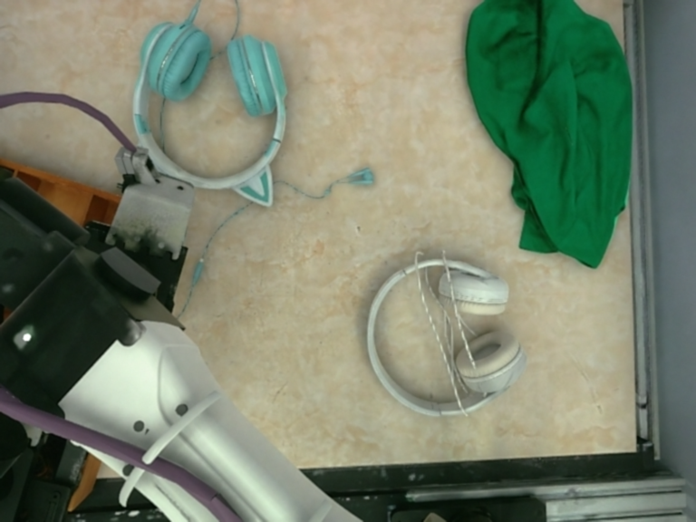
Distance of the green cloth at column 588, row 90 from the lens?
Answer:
~57.7 centimetres
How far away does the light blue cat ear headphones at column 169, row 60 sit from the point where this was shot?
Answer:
~49.8 centimetres
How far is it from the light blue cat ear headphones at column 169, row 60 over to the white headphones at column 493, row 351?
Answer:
~50.5 centimetres
